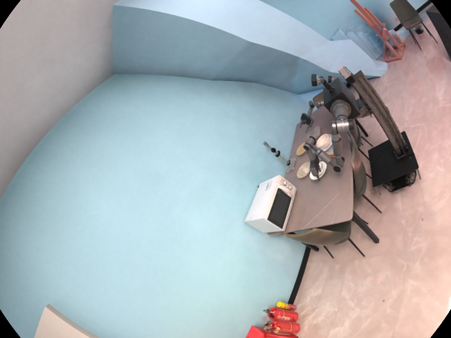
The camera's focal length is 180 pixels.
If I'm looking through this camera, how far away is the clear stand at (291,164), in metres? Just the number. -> 2.02
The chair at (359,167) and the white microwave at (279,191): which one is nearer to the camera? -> chair
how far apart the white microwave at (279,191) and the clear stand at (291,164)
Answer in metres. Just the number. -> 0.59
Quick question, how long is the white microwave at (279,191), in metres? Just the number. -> 0.56
